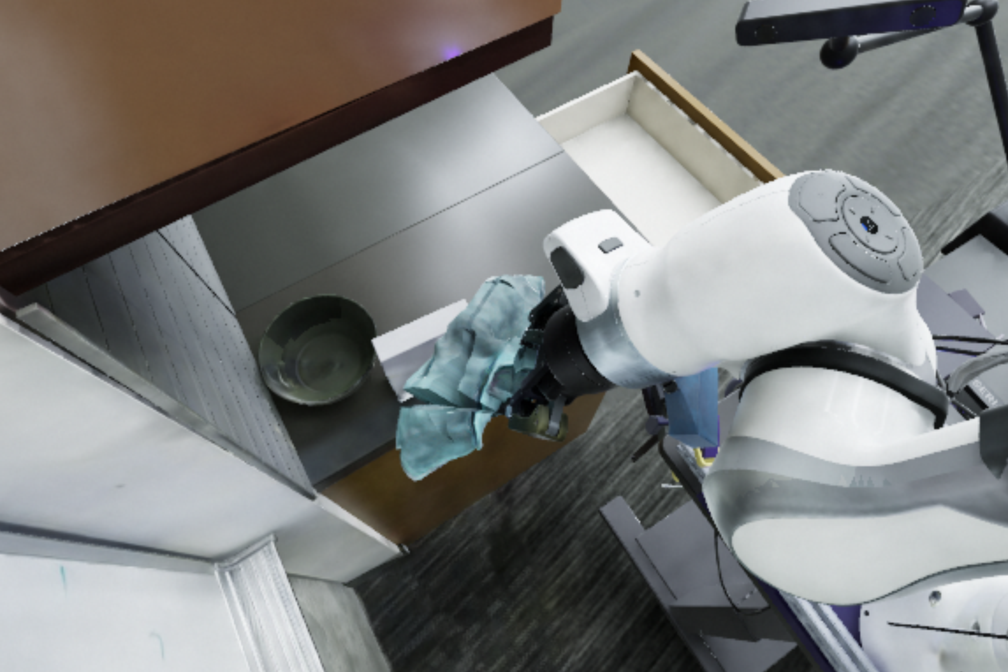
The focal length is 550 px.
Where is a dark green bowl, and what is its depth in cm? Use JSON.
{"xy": [294, 359], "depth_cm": 79.6}
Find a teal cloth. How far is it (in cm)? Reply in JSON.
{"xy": [461, 389], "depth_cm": 50.1}
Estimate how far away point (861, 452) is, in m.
0.243
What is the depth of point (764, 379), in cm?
31.5
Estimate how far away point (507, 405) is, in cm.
51.4
